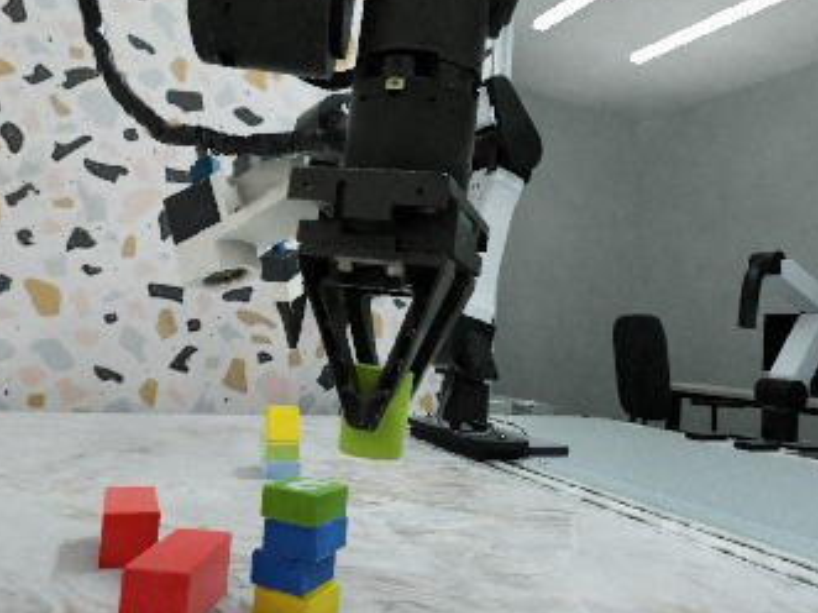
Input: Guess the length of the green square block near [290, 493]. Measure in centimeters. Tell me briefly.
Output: The maximum extent of the green square block near [290, 493] is roughly 3.8 centimeters.
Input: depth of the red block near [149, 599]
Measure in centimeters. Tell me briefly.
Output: Measured from the camera, the red block near [149, 599] is 26.0 centimeters away.
